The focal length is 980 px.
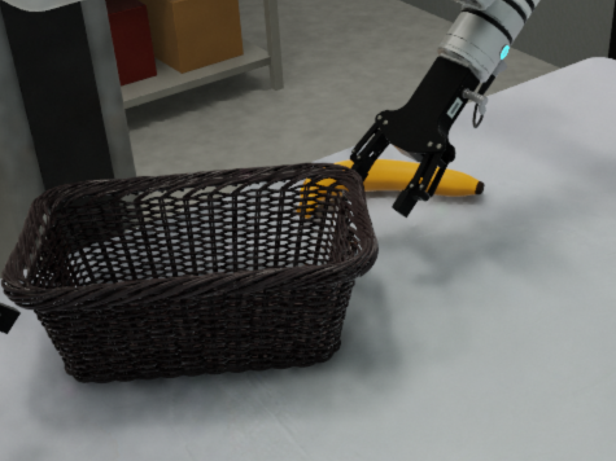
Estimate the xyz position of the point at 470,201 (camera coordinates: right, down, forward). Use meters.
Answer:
(0.173, -0.031, 1.034)

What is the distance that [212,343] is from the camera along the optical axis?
2.632 feet

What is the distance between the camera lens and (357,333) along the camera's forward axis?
2.812ft

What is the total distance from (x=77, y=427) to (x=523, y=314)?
1.290 feet

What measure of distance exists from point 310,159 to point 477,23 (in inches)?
71.12

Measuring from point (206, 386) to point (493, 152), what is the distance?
48.5cm

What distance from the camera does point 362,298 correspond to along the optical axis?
2.952 feet

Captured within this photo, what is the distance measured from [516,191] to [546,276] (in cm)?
16.0

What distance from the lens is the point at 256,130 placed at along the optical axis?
112.63 inches

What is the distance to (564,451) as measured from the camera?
2.371 ft

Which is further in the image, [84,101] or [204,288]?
[84,101]

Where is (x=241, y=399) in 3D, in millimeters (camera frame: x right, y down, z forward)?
(-54, 137, 795)

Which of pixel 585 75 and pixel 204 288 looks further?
pixel 585 75

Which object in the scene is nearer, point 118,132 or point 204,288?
point 204,288

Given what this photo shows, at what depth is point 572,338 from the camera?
83.3 centimetres

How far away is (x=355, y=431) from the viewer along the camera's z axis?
29.72 inches

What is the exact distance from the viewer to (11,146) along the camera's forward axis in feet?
3.763
